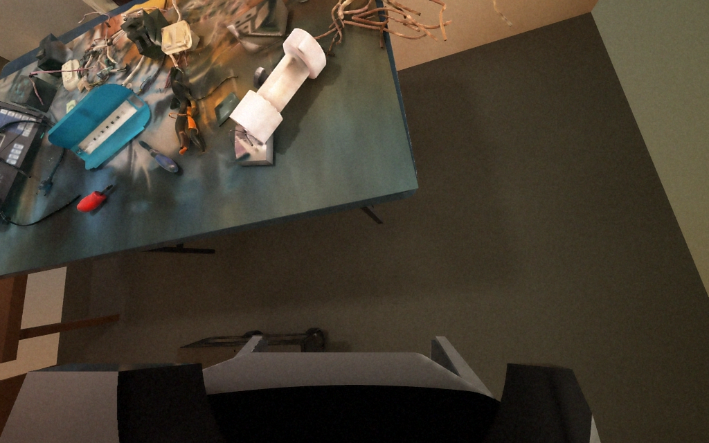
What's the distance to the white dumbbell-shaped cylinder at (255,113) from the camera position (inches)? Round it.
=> 16
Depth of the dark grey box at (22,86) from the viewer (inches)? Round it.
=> 27
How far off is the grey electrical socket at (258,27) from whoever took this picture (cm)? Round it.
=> 48
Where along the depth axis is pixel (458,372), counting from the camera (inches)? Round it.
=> 3
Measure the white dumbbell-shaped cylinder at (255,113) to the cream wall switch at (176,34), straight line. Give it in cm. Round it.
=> 37
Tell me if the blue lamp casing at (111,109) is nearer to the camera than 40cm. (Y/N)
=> N
